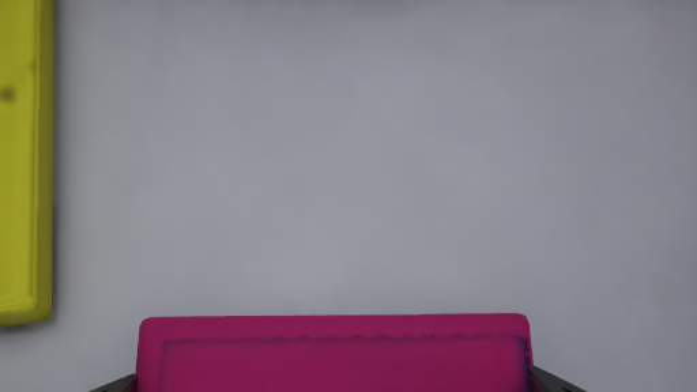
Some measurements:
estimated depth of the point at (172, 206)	18.5 cm
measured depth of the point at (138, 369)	11.9 cm
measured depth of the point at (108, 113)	19.4 cm
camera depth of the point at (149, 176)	18.8 cm
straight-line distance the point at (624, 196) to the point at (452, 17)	6.3 cm
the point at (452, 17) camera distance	20.5 cm
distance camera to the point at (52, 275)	17.8 cm
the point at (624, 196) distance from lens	18.6 cm
